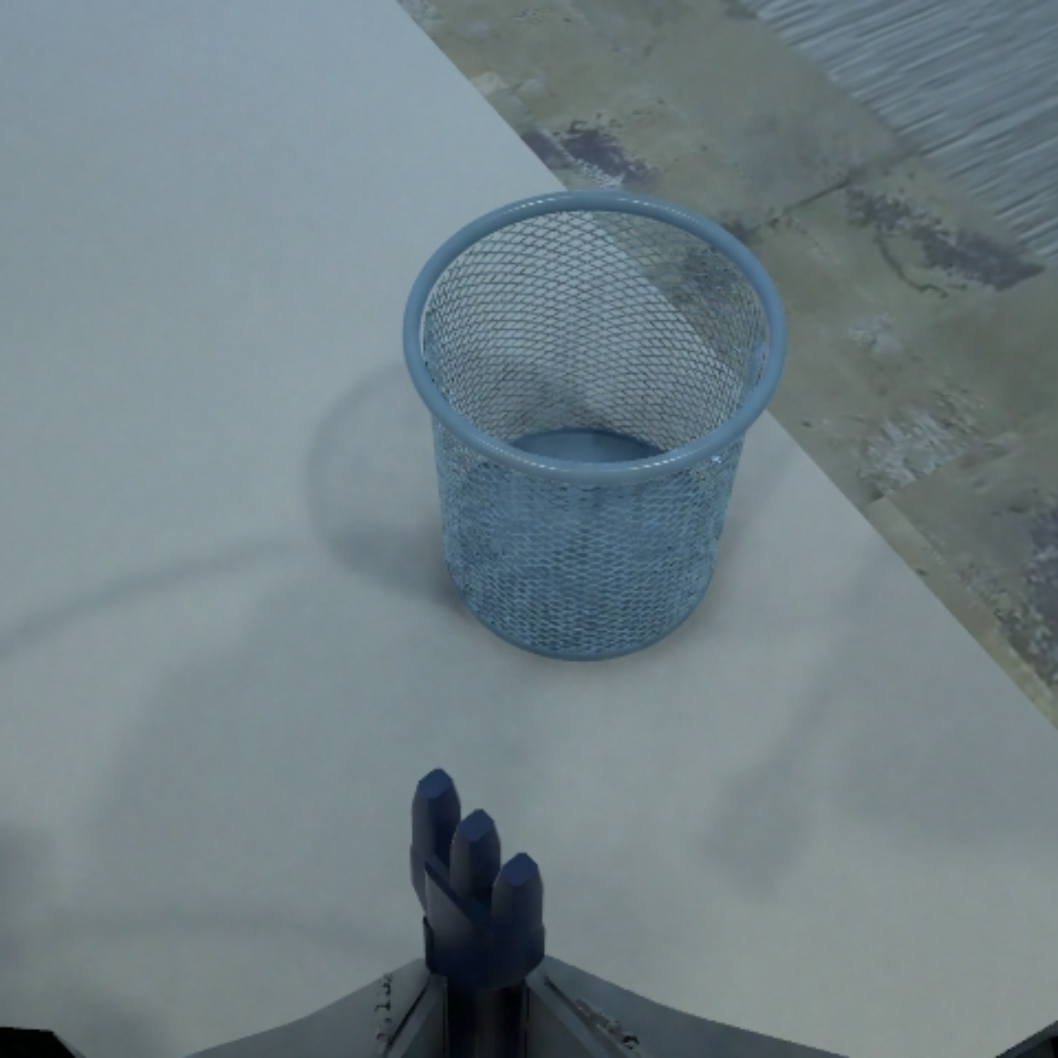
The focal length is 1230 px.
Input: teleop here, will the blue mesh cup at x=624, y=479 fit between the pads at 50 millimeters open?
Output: No.
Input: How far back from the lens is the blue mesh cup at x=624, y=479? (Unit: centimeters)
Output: 26.2
